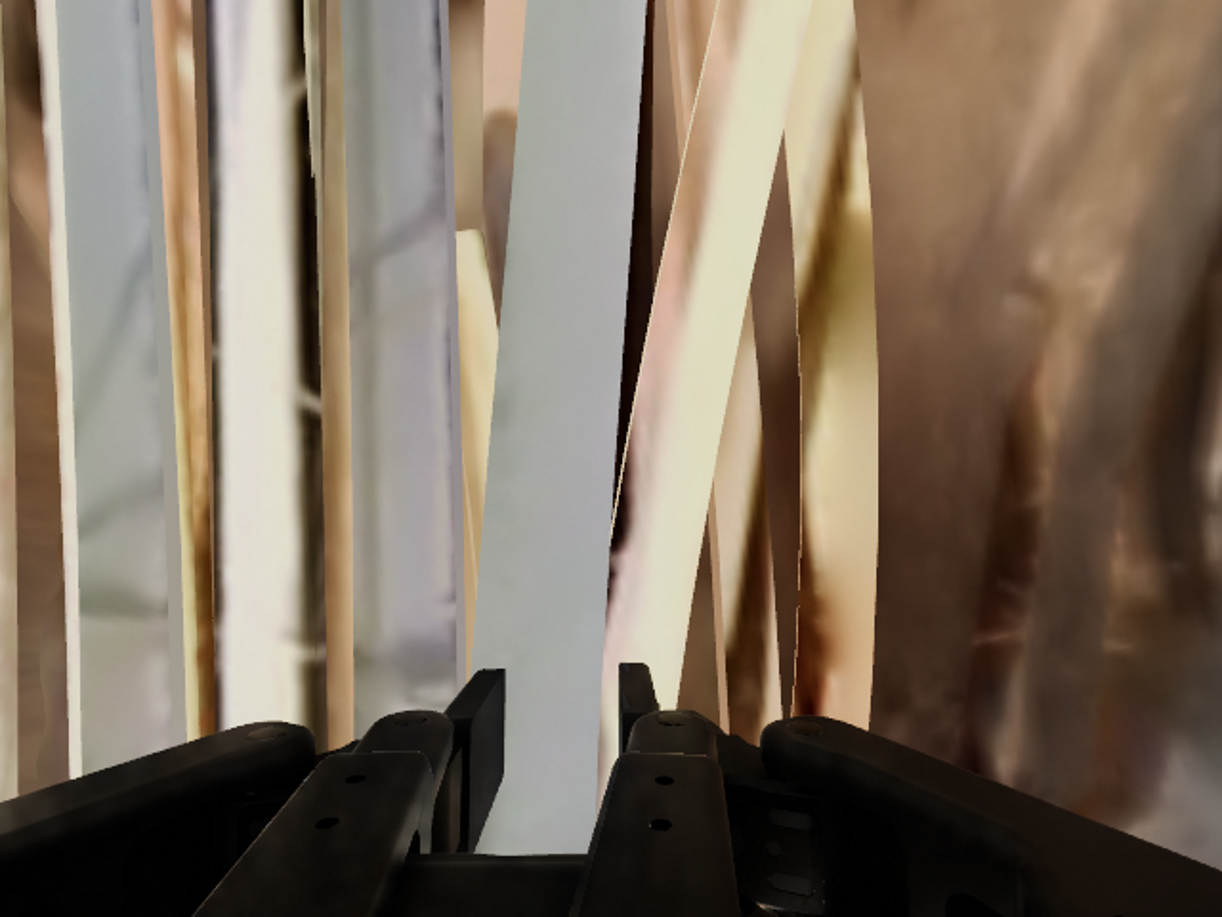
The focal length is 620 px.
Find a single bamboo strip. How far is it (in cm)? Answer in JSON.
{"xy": [400, 121], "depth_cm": 16.7}
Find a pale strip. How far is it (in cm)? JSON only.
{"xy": [548, 698], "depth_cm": 13.4}
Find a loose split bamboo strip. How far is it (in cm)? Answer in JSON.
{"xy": [835, 224], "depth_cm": 16.5}
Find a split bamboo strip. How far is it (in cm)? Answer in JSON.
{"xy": [256, 300], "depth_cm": 16.9}
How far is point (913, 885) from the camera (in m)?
0.067
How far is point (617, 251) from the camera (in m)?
0.145
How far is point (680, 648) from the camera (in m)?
0.160
